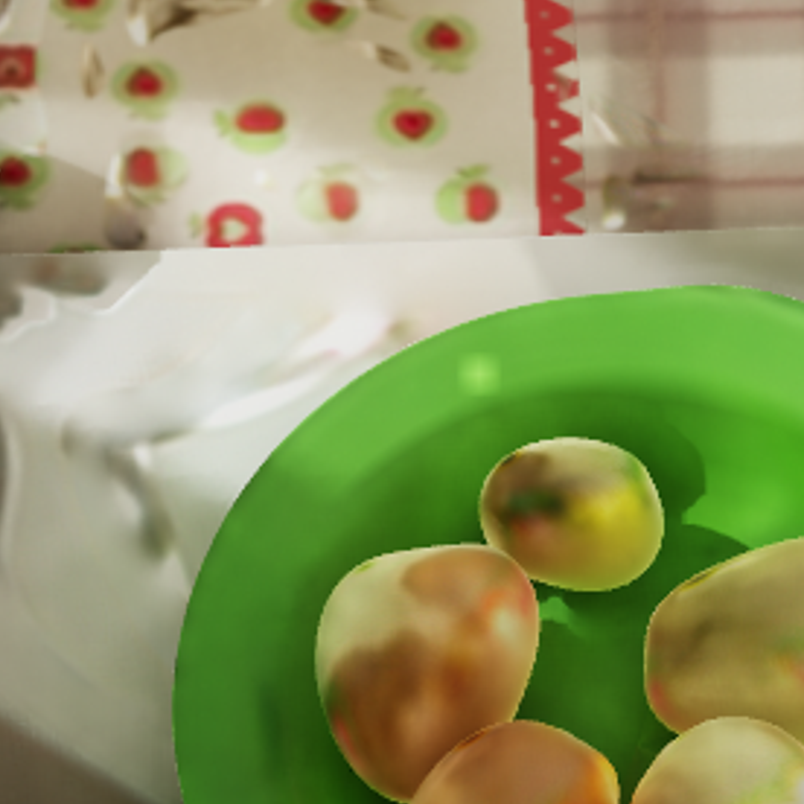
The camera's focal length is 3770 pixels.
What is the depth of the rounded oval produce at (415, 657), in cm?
86.3
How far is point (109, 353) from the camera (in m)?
0.923
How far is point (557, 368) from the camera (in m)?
0.889
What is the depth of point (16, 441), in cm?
91.2
